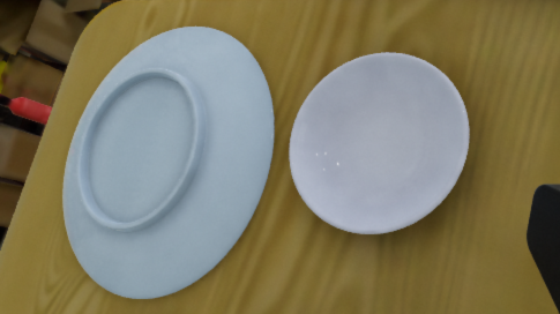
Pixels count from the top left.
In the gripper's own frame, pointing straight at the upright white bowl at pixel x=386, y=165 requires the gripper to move down.
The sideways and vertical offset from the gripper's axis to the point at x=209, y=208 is 4.8 cm to the left and 10.2 cm down.
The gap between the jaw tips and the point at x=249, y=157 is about 23.0 cm.
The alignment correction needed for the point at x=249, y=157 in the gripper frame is 2.2 cm to the left and 7.1 cm down.
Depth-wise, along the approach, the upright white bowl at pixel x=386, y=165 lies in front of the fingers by 17.1 cm.
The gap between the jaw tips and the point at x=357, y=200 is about 18.2 cm.
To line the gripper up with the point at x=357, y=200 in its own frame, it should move 3.9 cm to the right and 7.4 cm down.
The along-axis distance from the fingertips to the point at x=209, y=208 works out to 20.6 cm.
